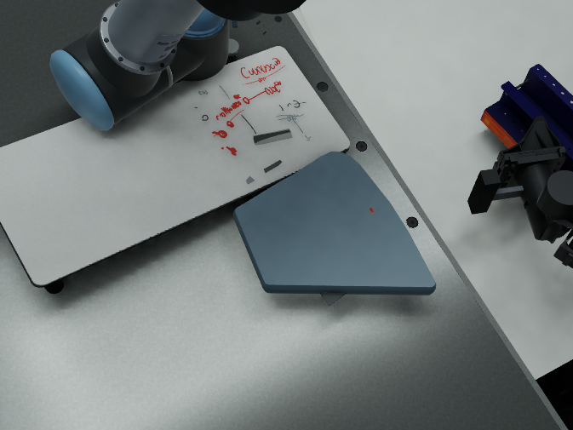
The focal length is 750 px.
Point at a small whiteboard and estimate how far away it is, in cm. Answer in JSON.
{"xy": [118, 170], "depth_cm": 96.5}
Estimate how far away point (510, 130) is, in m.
1.26
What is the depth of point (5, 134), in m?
1.02
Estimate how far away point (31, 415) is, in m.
0.89
